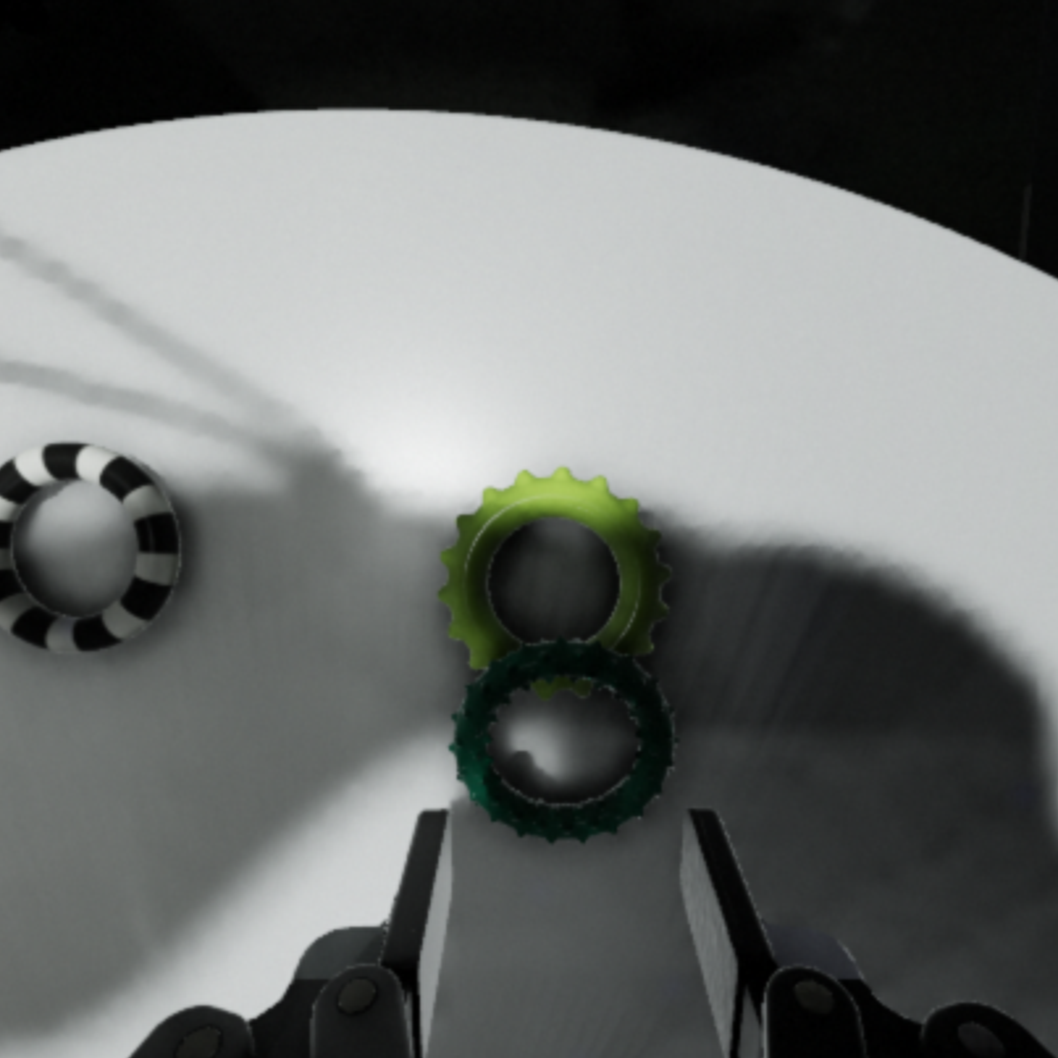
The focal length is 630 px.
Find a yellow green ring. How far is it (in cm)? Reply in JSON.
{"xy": [489, 636], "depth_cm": 17.5}
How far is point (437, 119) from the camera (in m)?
0.182
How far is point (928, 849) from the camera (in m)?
0.186
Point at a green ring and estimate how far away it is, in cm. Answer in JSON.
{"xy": [578, 825], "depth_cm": 17.8}
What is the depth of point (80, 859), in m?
0.192
